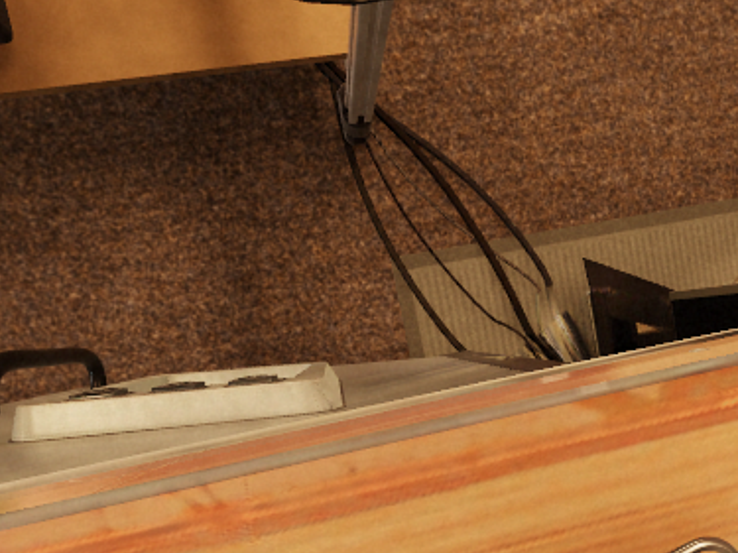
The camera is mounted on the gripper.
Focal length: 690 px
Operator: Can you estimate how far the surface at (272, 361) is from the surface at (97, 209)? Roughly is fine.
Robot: 20 cm.
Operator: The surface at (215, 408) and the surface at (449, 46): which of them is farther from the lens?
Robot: The surface at (449, 46).
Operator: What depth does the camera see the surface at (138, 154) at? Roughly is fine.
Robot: 68 cm.
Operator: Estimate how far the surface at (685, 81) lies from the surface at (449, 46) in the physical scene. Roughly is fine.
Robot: 25 cm.
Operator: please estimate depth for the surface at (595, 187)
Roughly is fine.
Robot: 70 cm.
